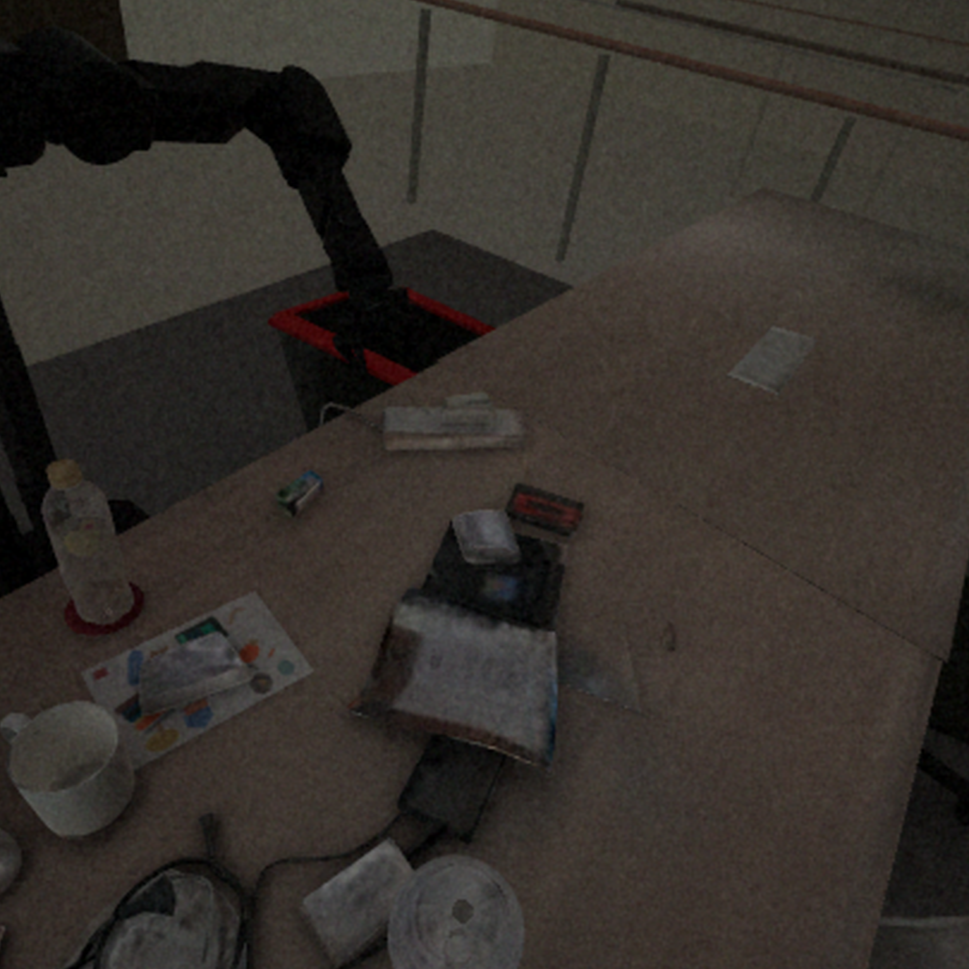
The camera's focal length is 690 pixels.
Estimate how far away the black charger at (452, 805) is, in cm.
69.8
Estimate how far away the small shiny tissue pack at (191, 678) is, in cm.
80.7
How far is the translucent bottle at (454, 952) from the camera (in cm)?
46.7
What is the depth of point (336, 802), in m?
0.708
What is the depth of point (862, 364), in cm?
166.4
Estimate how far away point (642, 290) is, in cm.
183.3
